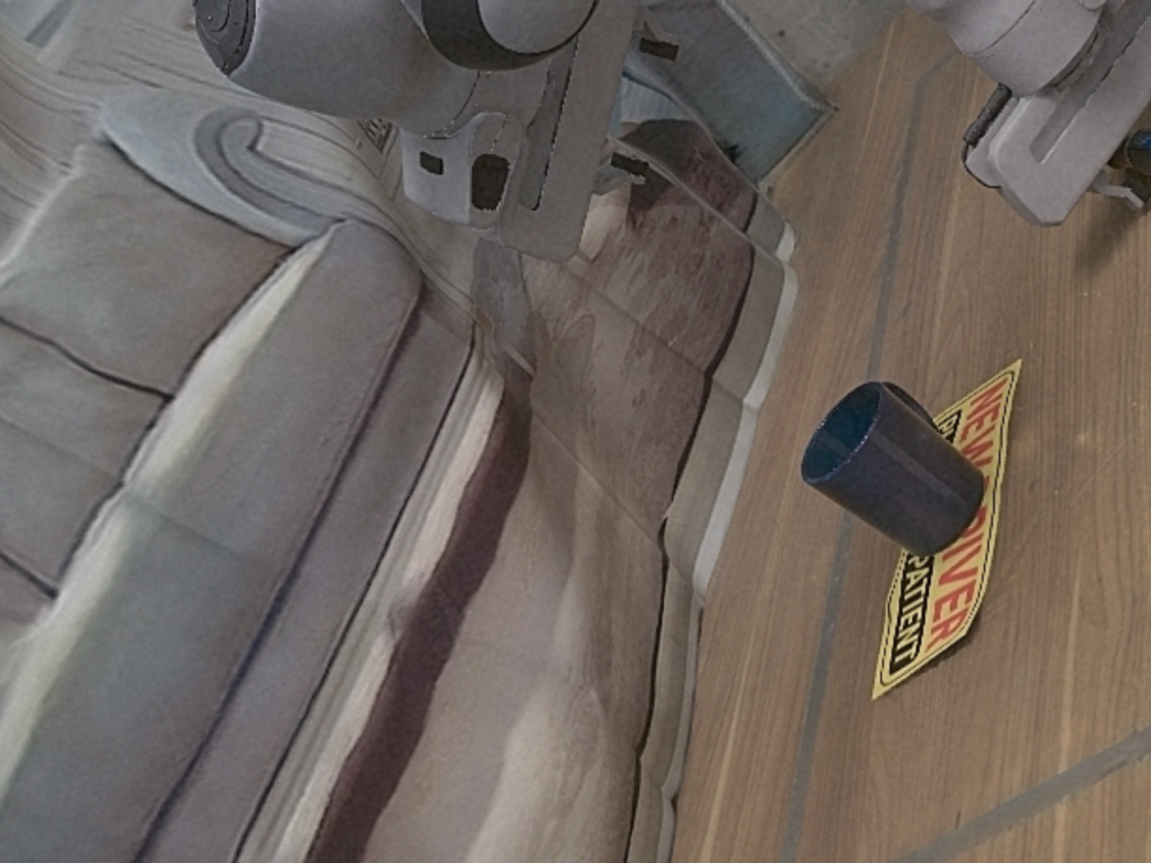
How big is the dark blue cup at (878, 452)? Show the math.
Real size ~ 12.6 cm
Edge pixels: (825, 416), (975, 518)
Size in the image = sqrt((975 - 825)**2 + (518 - 416)**2) = 181 px
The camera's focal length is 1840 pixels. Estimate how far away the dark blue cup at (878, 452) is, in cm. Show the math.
Distance = focal length * real size / size in the image = 1840 * 12.6 / 181 = 128.1 cm
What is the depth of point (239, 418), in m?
1.276
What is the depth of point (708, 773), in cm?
133.3
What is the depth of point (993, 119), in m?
1.251
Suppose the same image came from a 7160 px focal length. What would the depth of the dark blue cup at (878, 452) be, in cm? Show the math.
Distance = focal length * real size / size in the image = 7160 * 12.6 / 181 = 498.4 cm
